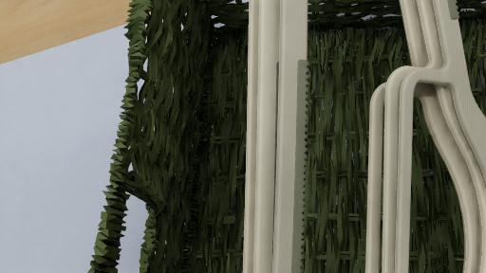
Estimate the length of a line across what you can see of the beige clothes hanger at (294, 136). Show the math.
Actual span ≈ 1.2 cm
Edge pixels: (277, 136), (307, 137)
Span in the image = √((307 - 277)² + (137 - 136)²) = 30 px
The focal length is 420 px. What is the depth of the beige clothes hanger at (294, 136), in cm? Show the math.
Distance = focal length × actual span / span in the image = 420 × 1.2 / 30 = 16.8 cm
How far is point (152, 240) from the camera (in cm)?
20.4
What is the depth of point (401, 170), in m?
0.17
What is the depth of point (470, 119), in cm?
18.4
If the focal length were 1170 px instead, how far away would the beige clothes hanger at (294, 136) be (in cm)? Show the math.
Distance = focal length × actual span / span in the image = 1170 × 1.2 / 30 = 46.8 cm
